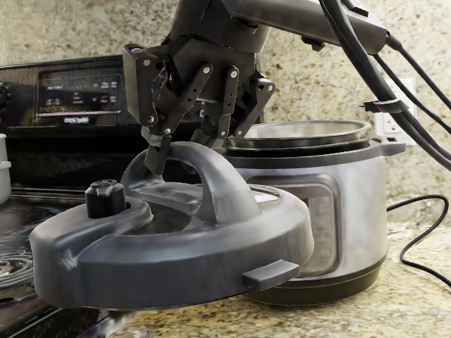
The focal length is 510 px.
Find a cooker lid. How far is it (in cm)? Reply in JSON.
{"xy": [182, 254], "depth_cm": 34.2}
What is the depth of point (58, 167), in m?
1.151
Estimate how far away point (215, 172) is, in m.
0.384
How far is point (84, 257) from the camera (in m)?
0.355
